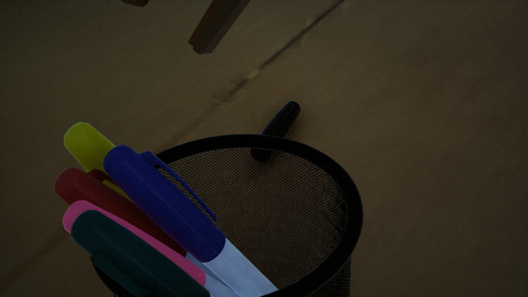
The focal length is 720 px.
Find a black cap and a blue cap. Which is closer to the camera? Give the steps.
Black cap: pixel (283, 117), depth ~ 44.4 cm
Blue cap: pixel (154, 189), depth ~ 22.9 cm
Comparison: 22.9 < 44.4
Closer to the camera: blue cap
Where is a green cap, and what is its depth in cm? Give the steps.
Pixel: (112, 255)
Opposite edges: (121, 286), (151, 246)
Apparent span = sqrt((151 - 121)**2 + (286 - 246)**2) = 50 px
Real span ~ 1.5 cm
Depth = focal length * real span / apparent span = 720 * 1.5 / 50 = 21.6 cm
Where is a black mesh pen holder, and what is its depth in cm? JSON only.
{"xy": [338, 267], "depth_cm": 21.9}
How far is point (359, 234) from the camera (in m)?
0.230
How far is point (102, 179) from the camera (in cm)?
23.4
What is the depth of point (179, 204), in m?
0.236
